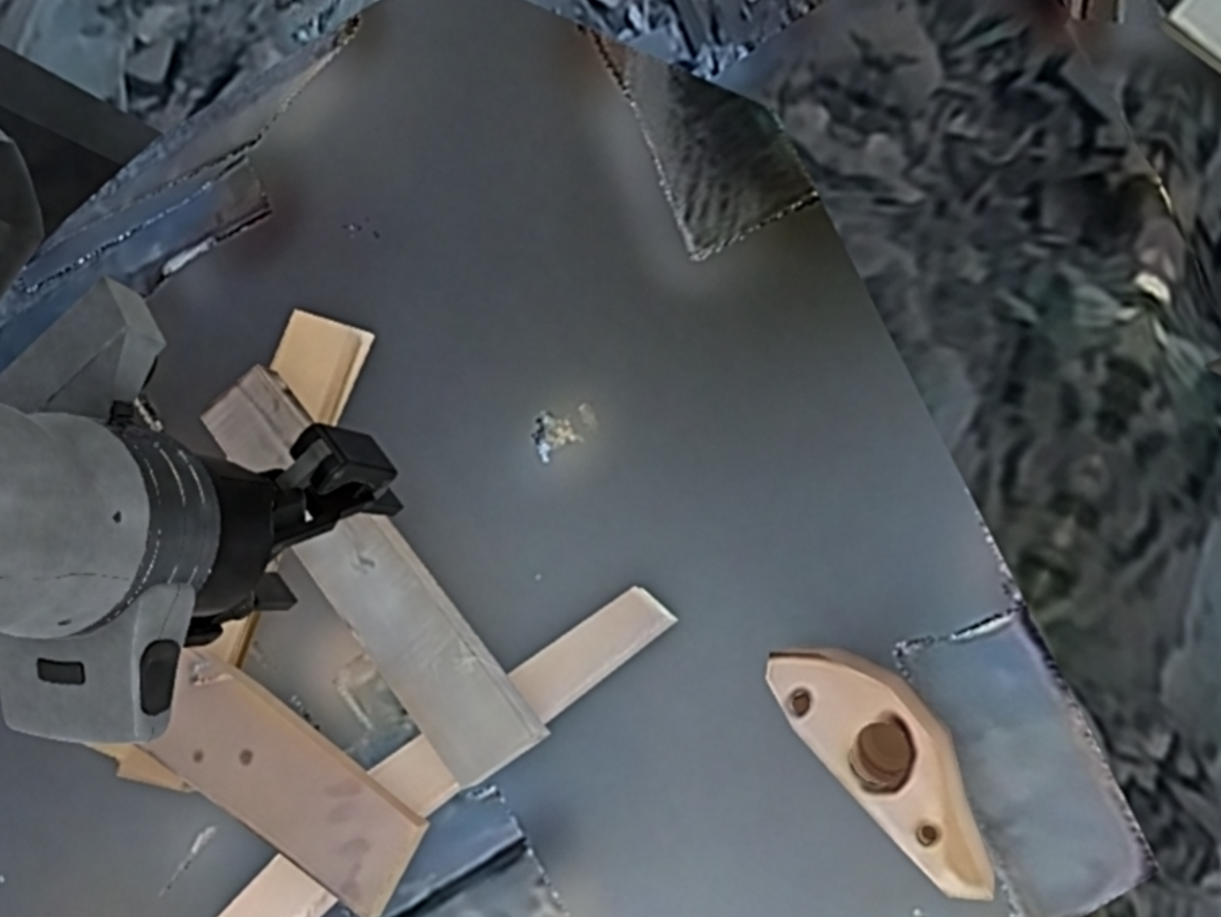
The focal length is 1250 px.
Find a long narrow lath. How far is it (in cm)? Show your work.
Location: (637, 619)
Edges: (525, 699), (655, 600)
Size in pixels = √((655 - 525)² + (699 - 600)²) = 163 px
Actual size ≈ 9.2 cm
Distance from the camera = focal length × actual size / size in pixels = 1250 × 9.2 / 163 = 70.6 cm
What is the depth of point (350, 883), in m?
0.689
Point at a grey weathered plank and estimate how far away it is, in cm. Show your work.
Location: (366, 593)
Edges: (378, 670), (459, 613)
Size in pixels = √((459 - 378)² + (670 - 613)²) = 99 px
Actual size ≈ 5.3 cm
Distance from the camera = focal length × actual size / size in pixels = 1250 × 5.3 / 99 = 66.9 cm
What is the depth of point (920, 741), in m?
0.574
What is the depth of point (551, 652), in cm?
69.4
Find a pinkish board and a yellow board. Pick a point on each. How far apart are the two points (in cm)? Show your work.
Pinkish board: at (211, 725), depth ≈ 71.7 cm
Yellow board: at (316, 362), depth ≈ 74.3 cm
Offset in the image plane ≈ 21.6 cm
Depth offset = 74.3 - 71.7 = 2.6 cm
Straight-line distance = √(offset in the image plane² + depth offset²) = √(21.6² + 2.6²) = 21.8 cm
